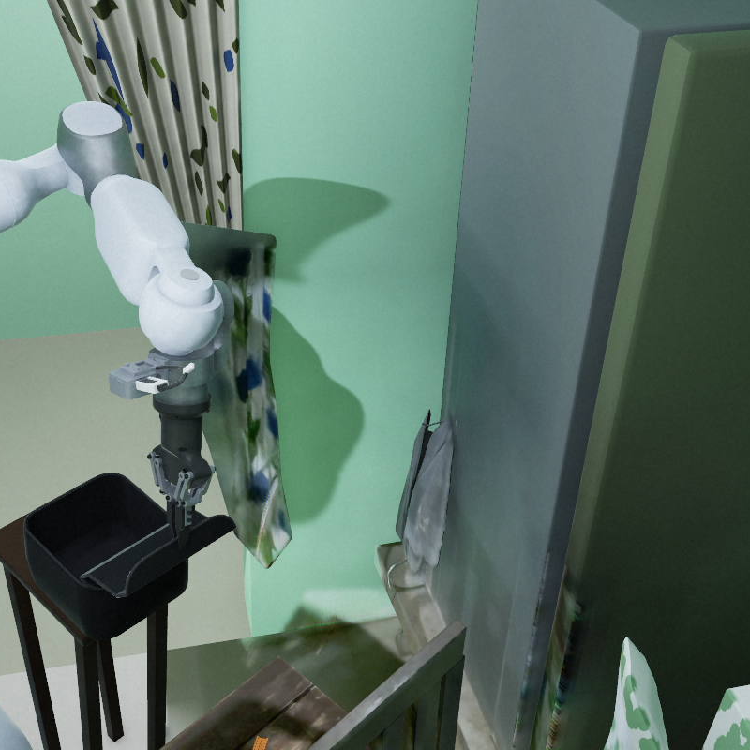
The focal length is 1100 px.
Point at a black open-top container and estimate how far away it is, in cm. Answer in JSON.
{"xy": [114, 584], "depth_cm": 136.9}
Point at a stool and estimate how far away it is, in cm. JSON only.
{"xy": [101, 662], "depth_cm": 198.5}
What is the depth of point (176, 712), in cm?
220.2
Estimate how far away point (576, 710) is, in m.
1.676
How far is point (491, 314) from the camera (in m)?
1.616
